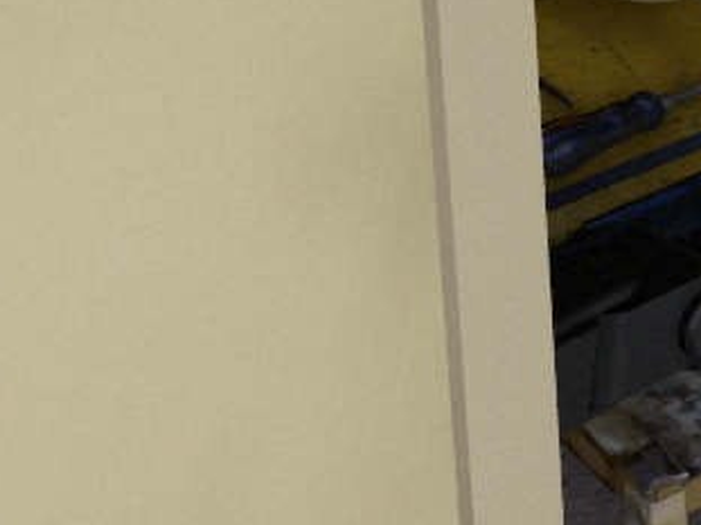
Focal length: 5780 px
Does the spot at pixel column 445, row 230 lie beyond 3 metres of the camera?
Nope.

If I'm looking through this camera, how far away is the spot at pixel column 681, row 300?
3.05 metres.

Can you tell if the spot at pixel column 510, row 271 is closer to the camera than the spot at pixel column 609, row 339?
Yep.

Which one's further back, the spot at pixel column 648, row 91 or the spot at pixel column 442, row 100?
The spot at pixel column 648, row 91.

Please report the distance between the lens and the spot at pixel column 668, row 316.
3.04 metres.

